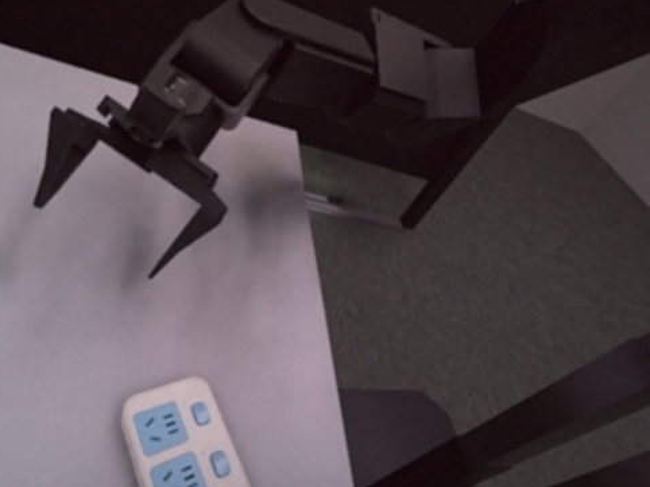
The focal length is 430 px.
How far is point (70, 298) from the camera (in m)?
0.403
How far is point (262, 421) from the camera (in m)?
0.396
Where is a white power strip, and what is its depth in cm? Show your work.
Position in the image: (198, 471)
Endpoints: (137, 479), (234, 449)
Apparent span = sqrt((234 - 137)^2 + (479 - 449)^2) = 102 px
True span ≈ 7.3 cm
Distance = focal length * true span / apparent span = 430 * 7.3 / 102 = 30.8 cm
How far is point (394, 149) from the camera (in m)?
1.760
